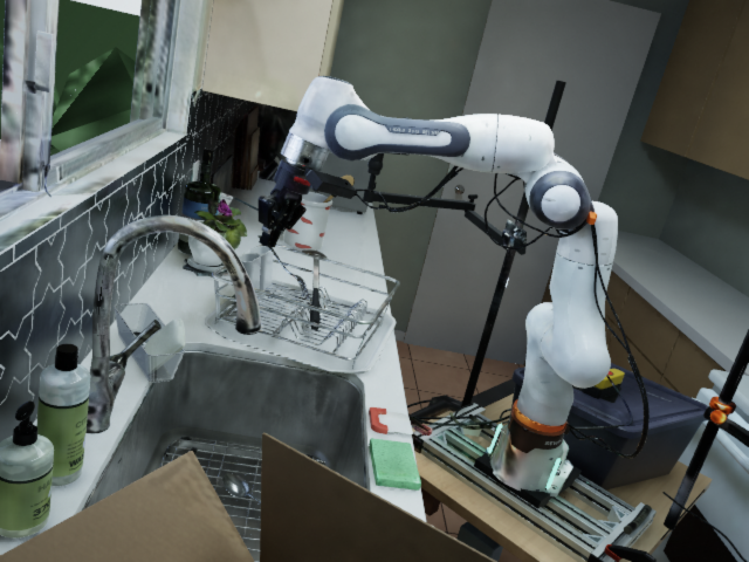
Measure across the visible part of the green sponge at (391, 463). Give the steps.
Physical size ≈ 7.9 cm
Edge pixels: (372, 461), (416, 466)
Size in pixels = √((416 − 372)² + (466 − 461)²) = 44 px
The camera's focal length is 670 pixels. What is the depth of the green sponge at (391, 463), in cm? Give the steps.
Distance = focal length × physical size ÷ size in pixels = 670 × 7.9 ÷ 44 = 120.3 cm
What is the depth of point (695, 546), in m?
1.849
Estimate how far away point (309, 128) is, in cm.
128.1
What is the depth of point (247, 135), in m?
2.702
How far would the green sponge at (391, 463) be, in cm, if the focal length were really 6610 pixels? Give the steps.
Distance = focal length × physical size ÷ size in pixels = 6610 × 7.9 ÷ 44 = 1186.8 cm
